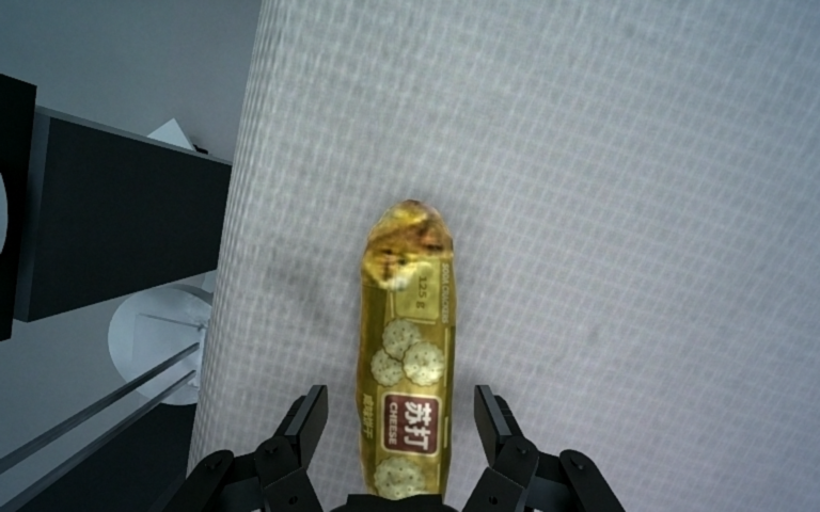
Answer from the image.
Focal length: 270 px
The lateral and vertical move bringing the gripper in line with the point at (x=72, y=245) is 24.2 cm to the left and 8.0 cm up.
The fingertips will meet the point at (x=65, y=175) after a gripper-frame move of 22.6 cm to the left, 12.8 cm up and 4.5 cm forward.
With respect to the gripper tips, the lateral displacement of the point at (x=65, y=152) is 22.1 cm to the left.
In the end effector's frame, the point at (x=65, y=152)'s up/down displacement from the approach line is 14.3 cm up.
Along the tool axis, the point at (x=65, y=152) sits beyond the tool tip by 4.4 cm.
